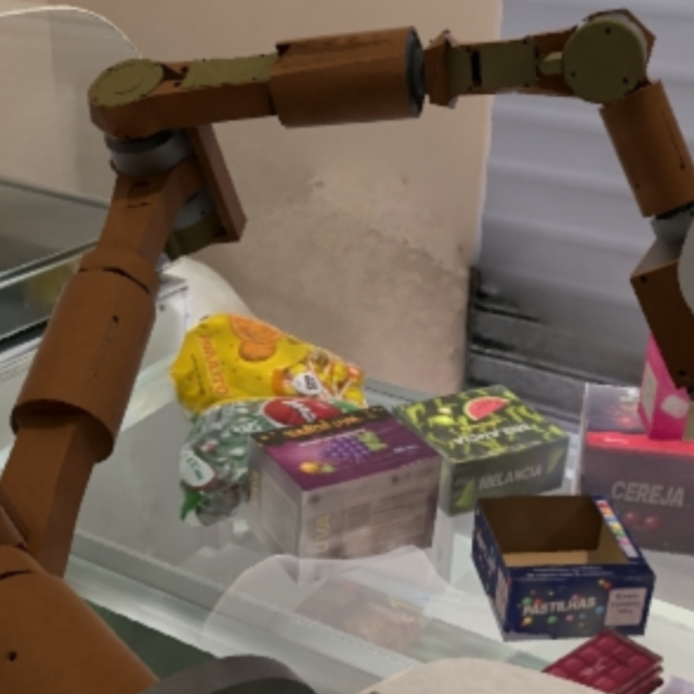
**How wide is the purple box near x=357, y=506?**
Approximately 167 millimetres

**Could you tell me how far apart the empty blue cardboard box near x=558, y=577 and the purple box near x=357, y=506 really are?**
Approximately 178 millimetres

